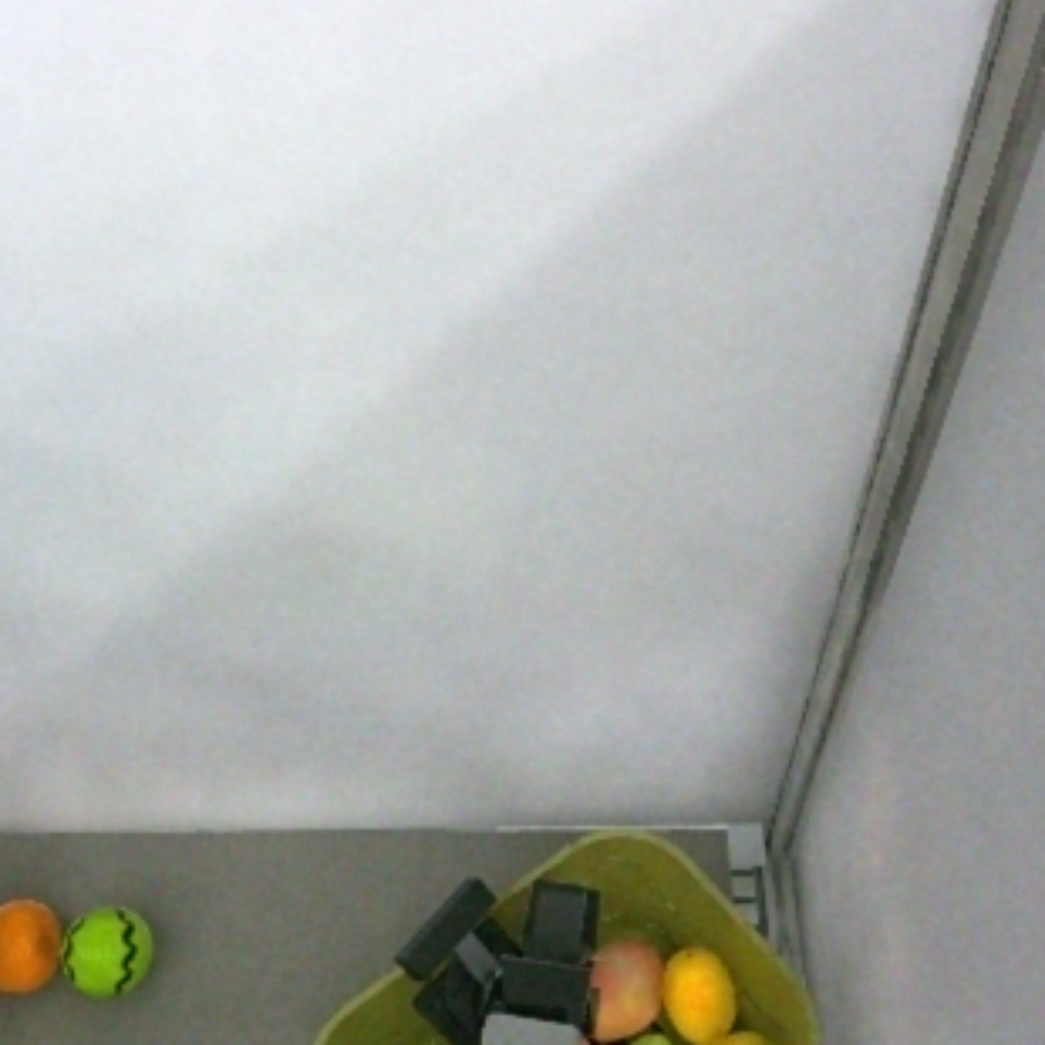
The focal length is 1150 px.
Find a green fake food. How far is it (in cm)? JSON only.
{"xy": [99, 965], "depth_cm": 108.2}
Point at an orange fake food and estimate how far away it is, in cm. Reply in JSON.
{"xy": [15, 962], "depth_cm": 110.1}
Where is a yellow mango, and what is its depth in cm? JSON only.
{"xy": [692, 1006], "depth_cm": 100.3}
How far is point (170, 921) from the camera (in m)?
1.179
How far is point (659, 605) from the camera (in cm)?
88.8
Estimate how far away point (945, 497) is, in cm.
68.2
